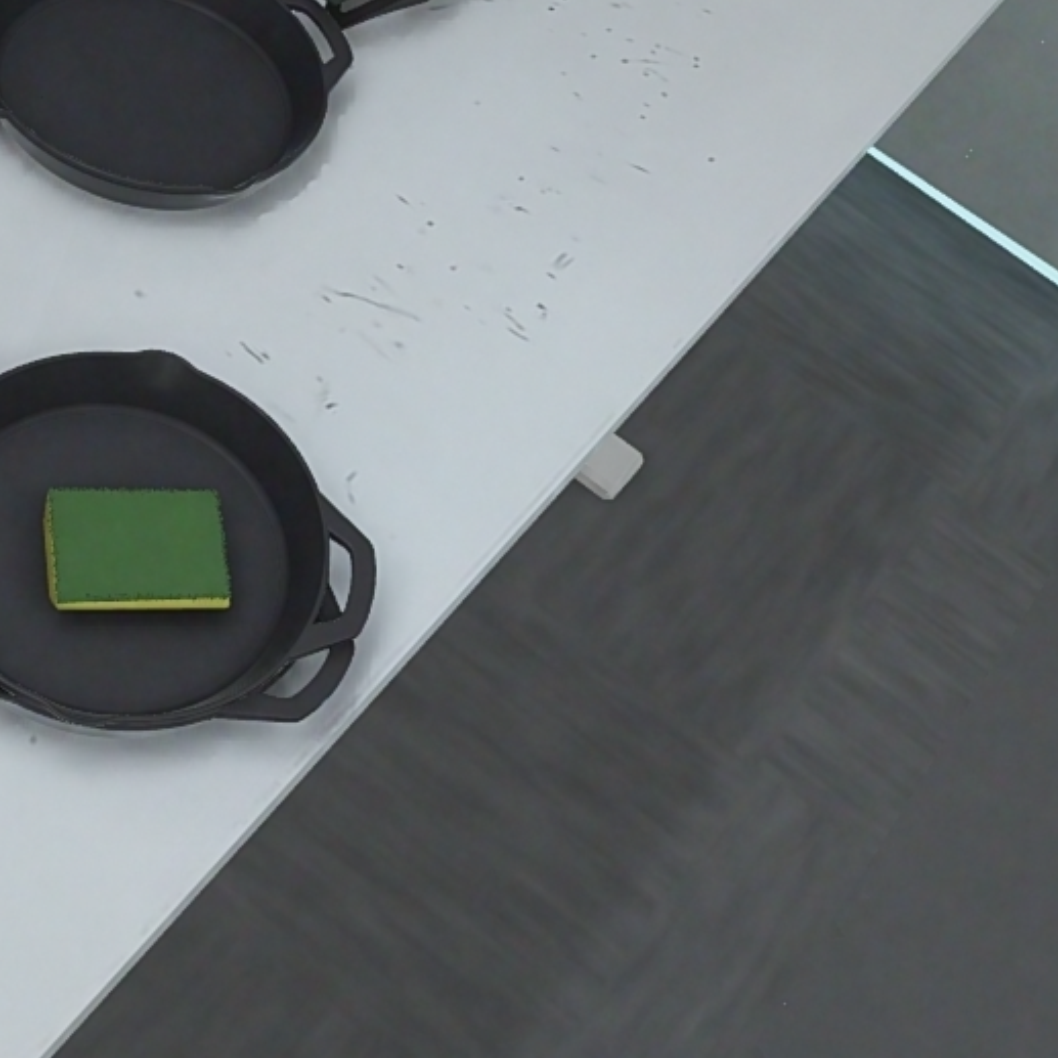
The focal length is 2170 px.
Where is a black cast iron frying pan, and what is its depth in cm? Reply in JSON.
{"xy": [152, 62], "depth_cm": 140.0}
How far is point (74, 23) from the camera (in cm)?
139.9
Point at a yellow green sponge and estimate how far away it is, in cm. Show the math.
Pixel: (144, 551)
Edges: (45, 548), (224, 548)
Size in pixels = 224 - 45 = 179 px
Physical size: about 9.3 cm
Depth = focal length * physical size / size in pixels = 2170 * 9.3 / 179 = 112.7 cm
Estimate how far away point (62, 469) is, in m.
1.171
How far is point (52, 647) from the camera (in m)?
1.112
